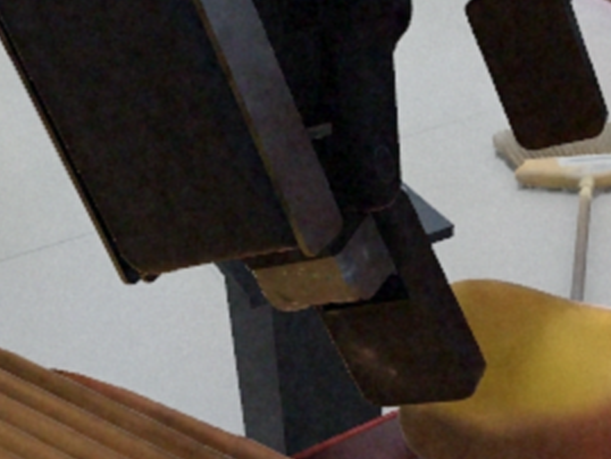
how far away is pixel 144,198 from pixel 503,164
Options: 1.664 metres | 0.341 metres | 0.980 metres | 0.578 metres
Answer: 1.664 metres
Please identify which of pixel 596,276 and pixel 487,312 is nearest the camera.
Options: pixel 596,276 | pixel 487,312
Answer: pixel 487,312
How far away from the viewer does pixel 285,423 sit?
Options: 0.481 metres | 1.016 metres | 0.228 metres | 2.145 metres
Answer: 1.016 metres
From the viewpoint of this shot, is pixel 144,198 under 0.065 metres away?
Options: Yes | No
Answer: No
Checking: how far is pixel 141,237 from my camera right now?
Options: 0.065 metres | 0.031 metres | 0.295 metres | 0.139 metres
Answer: 0.139 metres
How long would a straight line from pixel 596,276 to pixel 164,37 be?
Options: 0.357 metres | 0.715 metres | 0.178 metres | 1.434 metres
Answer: 1.434 metres
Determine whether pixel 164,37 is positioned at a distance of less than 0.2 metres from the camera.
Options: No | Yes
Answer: Yes
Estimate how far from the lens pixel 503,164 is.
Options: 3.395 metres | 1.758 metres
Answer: 1.758 metres
